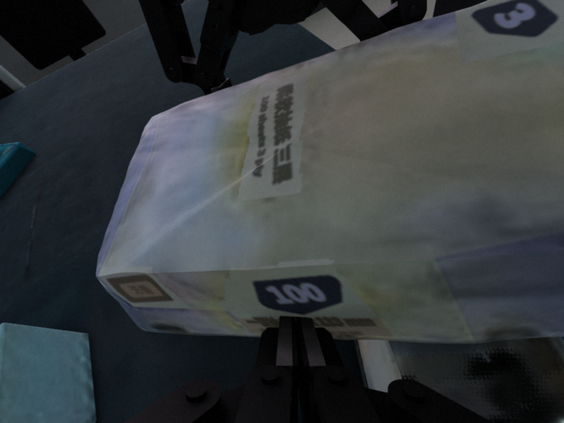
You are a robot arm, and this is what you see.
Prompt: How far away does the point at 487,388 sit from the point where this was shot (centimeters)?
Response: 13.6 centimeters

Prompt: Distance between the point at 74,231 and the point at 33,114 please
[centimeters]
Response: 37.5 centimeters

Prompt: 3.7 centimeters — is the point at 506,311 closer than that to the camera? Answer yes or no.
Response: no

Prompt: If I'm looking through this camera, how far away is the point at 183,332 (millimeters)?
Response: 149 millimeters

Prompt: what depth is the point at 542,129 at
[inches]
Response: 3.0 inches

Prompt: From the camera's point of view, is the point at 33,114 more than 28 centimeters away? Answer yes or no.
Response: yes

